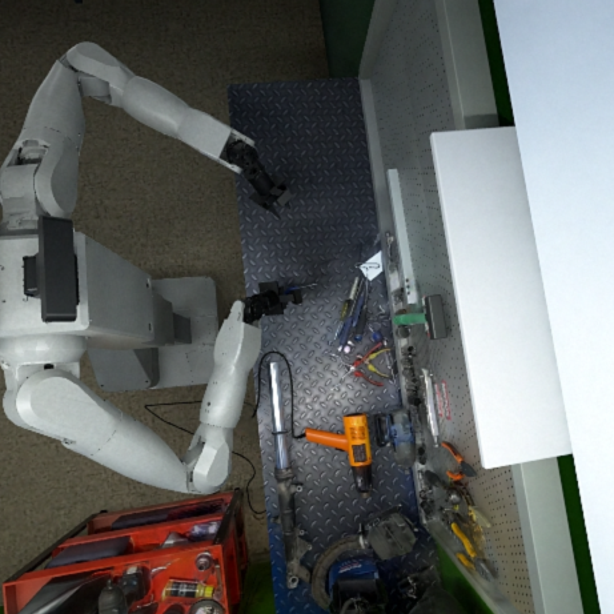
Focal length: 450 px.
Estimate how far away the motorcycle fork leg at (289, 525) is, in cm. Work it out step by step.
Actual size ≈ 44.0 cm
Edge pixels: (277, 435), (297, 583)
Apparent size = √((297 − 277)² + (583 − 435)²) = 149 px
Depth = focal length × actual size / apparent size = 450 × 44.0 / 149 = 132.9 cm
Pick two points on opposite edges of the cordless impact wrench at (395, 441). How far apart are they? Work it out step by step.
Actual size ≈ 15.9 cm
Edge pixels: (390, 410), (400, 468)
Apparent size = √((400 − 390)² + (468 − 410)²) = 59 px
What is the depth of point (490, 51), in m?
0.800
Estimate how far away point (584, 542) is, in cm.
71.2
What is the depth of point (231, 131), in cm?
114.4
